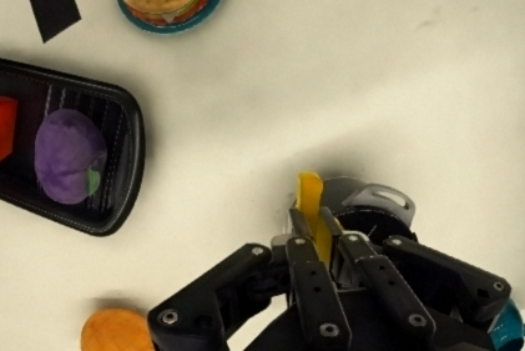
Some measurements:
Distance from the fingertips to the purple toy eggplant: 188 millimeters.
To land the fingertips on the orange pineapple @ (119, 337), translate the gripper 176 millimeters to the left, 182 millimeters down and 81 millimeters forward.
Relative to the jaws and in their own frame, the red carton @ (0, 104) is 271 millimeters to the left, 77 millimeters up and 97 millimeters forward.
